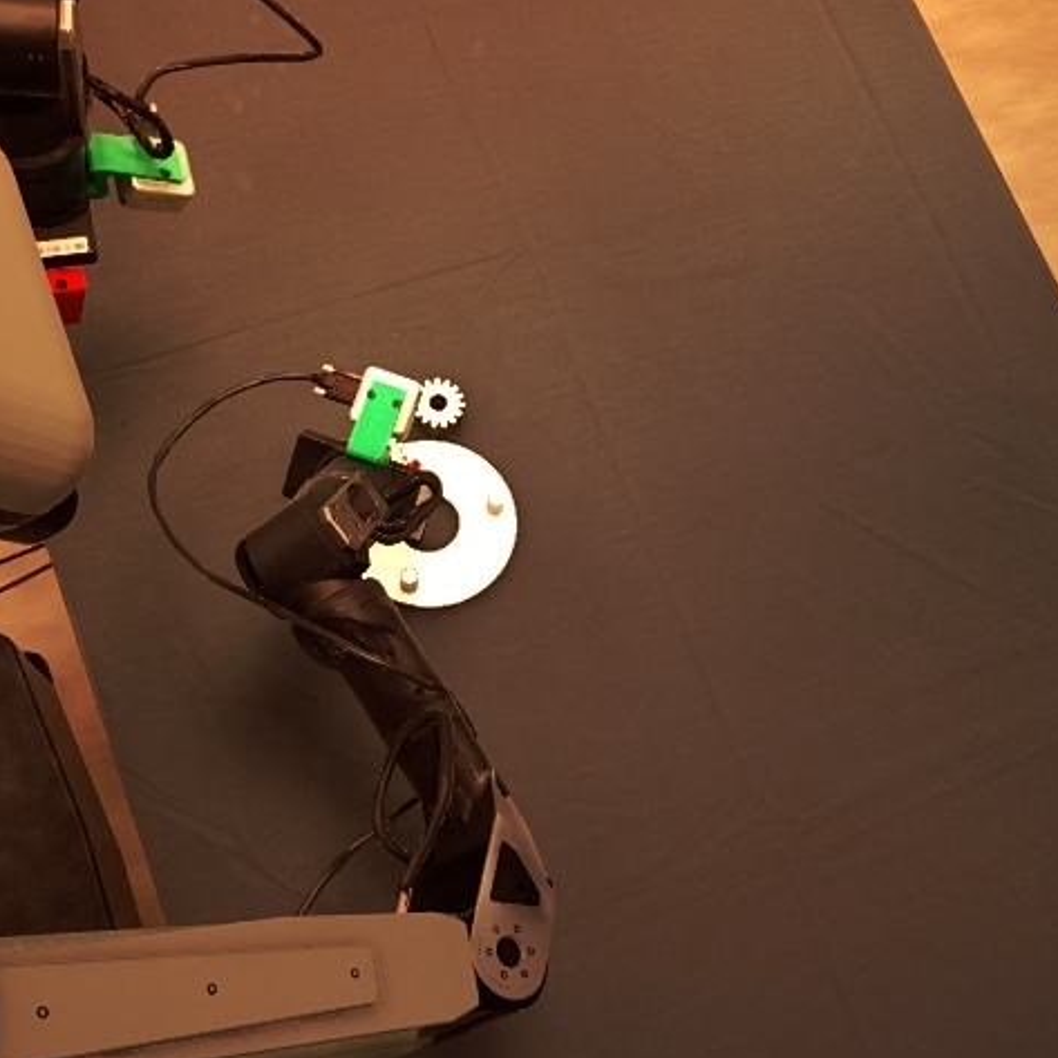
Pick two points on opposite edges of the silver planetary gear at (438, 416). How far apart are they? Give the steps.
Actual span ≈ 4.8 cm
Edge pixels: (433, 438), (447, 380)
Span in pixels = sqrt((447 - 433)^2 + (438 - 380)^2) = 60 px
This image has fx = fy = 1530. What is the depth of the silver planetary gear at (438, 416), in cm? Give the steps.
Depth = focal length * actual span / span in pixels = 1530 * 4.8 / 60 = 122.4 cm
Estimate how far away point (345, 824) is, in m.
1.146
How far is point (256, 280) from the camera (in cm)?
126.8
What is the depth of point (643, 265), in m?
1.331
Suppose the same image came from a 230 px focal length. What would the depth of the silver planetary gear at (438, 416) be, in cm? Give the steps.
Depth = focal length * actual span / span in pixels = 230 * 4.8 / 60 = 18.4 cm
